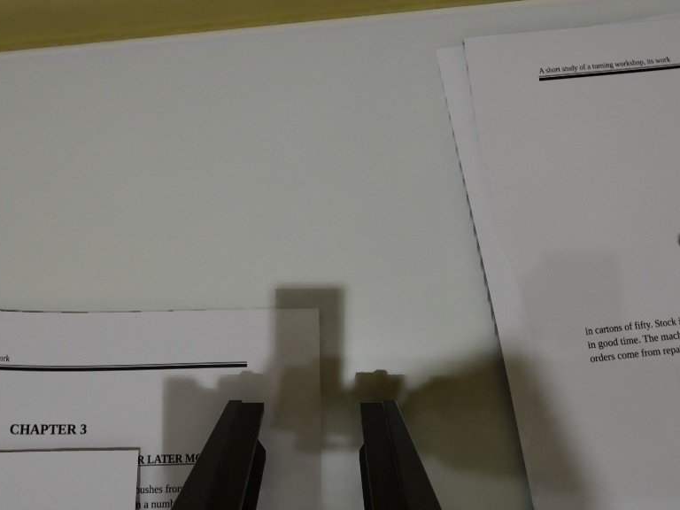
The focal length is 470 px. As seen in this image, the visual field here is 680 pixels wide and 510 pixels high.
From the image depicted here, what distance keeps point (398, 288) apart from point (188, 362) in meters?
0.090

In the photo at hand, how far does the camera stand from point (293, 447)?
182 mm

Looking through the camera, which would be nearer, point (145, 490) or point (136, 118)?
point (145, 490)

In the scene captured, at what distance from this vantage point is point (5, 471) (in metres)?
0.174

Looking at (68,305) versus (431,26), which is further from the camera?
(431,26)

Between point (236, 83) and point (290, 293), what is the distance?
9.5 cm

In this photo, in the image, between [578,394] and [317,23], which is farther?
[317,23]

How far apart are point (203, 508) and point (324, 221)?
0.379 ft

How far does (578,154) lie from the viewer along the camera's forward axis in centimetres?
19.9

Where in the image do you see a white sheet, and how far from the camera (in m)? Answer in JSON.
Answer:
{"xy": [512, 338], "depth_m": 0.187}

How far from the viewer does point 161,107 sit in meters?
0.201

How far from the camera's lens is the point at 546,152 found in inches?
7.83

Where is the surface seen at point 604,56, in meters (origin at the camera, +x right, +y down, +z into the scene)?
(0.114, -0.086, 0.206)

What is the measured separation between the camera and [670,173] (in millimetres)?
199

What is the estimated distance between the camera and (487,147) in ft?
0.652

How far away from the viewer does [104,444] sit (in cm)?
17.9

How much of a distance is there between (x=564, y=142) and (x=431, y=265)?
77 millimetres

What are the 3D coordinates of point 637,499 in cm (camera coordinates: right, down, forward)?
(11.2, 9.3, 18.0)
